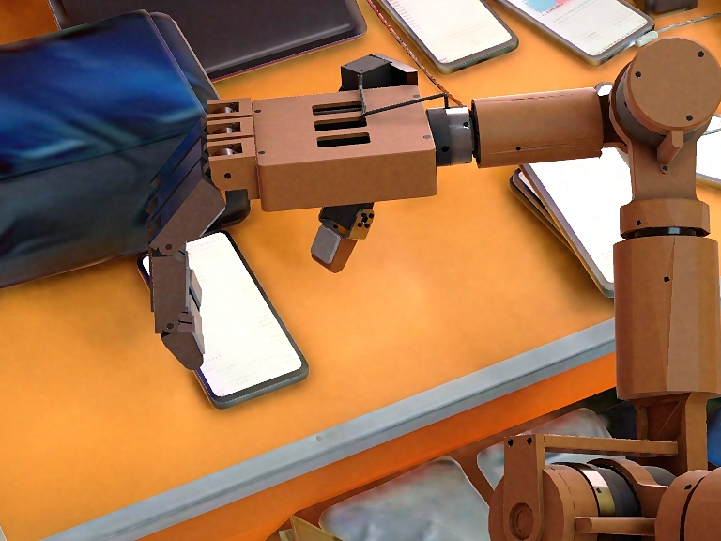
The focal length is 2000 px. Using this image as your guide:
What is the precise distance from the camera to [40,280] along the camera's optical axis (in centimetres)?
160.3

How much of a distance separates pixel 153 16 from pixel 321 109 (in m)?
0.274

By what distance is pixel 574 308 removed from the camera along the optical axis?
157.2 cm

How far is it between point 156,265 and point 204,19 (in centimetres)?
42.2

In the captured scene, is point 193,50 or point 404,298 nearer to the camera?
point 404,298

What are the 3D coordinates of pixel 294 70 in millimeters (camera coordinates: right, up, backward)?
(-59, 177, -1772)

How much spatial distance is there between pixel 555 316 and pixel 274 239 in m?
0.240

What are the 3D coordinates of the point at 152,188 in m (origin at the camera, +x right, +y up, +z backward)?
(-0.163, 0.064, -1.567)

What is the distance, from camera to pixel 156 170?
1.564 m

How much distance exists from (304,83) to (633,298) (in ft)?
1.657

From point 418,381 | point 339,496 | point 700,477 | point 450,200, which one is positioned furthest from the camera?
point 339,496

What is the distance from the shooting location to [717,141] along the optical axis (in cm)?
168.4

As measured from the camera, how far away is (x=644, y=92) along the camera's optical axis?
1.340 meters

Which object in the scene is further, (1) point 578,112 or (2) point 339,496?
(2) point 339,496

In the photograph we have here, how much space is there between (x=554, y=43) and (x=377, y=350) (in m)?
0.395

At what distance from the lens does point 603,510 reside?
49.74 inches

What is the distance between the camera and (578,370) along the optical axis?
1.556 m

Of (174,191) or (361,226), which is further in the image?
(361,226)

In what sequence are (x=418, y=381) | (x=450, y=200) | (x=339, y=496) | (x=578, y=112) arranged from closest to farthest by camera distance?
1. (x=578, y=112)
2. (x=418, y=381)
3. (x=450, y=200)
4. (x=339, y=496)

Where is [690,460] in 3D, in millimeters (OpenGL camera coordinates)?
(220, -127, -1336)

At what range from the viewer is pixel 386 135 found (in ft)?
4.581

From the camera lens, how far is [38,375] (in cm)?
153.5

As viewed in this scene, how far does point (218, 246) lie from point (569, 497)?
46.2cm
